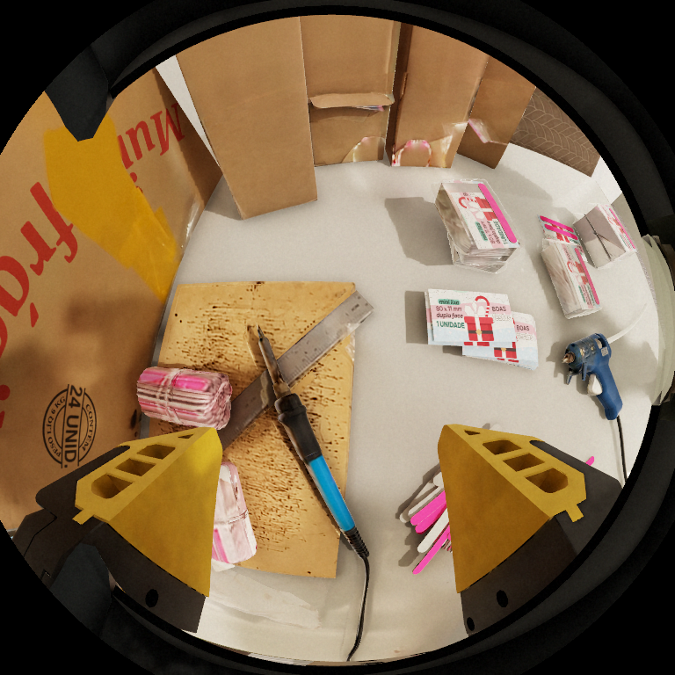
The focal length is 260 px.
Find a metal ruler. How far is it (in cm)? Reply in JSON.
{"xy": [332, 336], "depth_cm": 23.0}
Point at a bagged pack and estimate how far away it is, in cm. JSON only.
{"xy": [473, 222], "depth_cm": 20.0}
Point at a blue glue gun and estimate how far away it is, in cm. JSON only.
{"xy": [595, 353], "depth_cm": 20.1}
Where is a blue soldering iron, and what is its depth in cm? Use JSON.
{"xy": [305, 447], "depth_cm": 18.7}
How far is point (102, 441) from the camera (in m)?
0.143
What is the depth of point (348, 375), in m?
0.221
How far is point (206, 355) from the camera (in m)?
0.227
